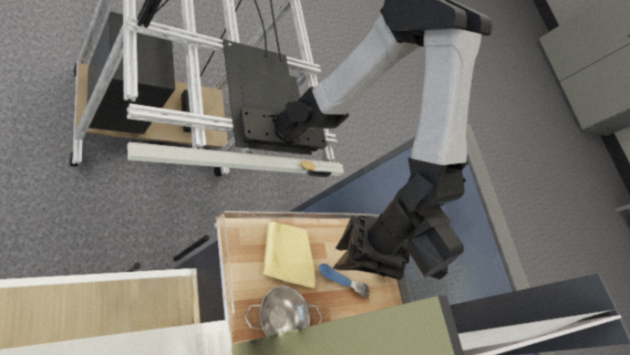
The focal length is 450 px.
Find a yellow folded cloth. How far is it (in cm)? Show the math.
Location: (288, 264)
Edge pixels: (288, 281), (294, 227)
Apparent size = √((294 - 288)² + (281 - 227)²) = 54 px
Physical size ≈ 10.2 cm
Distance from the camera = focal length × physical size / apparent size = 450 × 10.2 / 54 = 85.0 cm
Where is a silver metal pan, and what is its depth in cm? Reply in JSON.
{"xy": [277, 302], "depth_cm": 76.1}
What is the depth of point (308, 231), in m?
0.87
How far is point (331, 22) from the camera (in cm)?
229.6
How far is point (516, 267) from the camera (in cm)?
79.6
